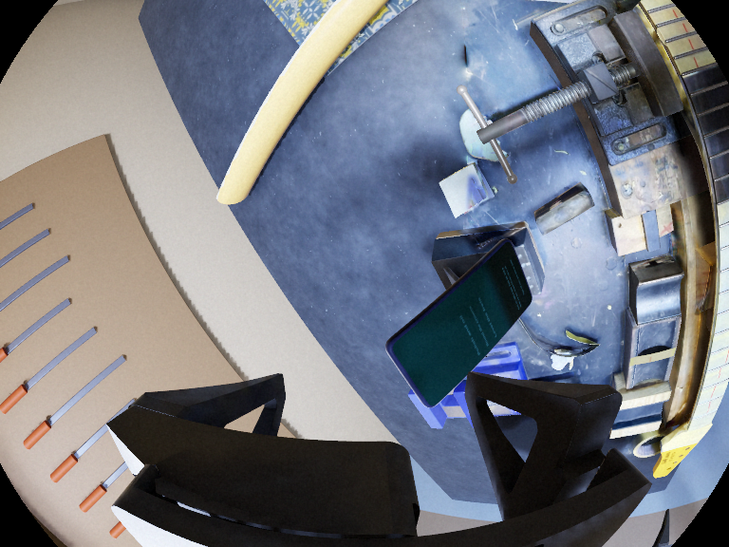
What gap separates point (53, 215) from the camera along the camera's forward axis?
1.276 ft

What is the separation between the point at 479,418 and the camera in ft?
0.348

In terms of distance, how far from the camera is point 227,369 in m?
0.668

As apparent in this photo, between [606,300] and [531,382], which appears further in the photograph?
[606,300]

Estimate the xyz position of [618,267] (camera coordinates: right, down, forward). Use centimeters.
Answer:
(28.6, -0.7, 22.8)

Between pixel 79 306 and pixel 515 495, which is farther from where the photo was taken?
pixel 79 306

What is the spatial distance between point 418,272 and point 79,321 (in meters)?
0.742

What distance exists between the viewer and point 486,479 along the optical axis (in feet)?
1.856

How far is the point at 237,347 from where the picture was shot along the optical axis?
2.388ft

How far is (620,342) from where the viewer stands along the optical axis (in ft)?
0.847

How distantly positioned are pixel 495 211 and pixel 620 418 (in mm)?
364

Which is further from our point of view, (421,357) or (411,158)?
(411,158)

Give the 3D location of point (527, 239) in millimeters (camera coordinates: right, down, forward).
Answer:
(159, -33, 244)

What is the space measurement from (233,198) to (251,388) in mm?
398

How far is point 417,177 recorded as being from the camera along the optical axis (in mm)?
308

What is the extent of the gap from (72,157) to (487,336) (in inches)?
39.97

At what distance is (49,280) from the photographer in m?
0.366
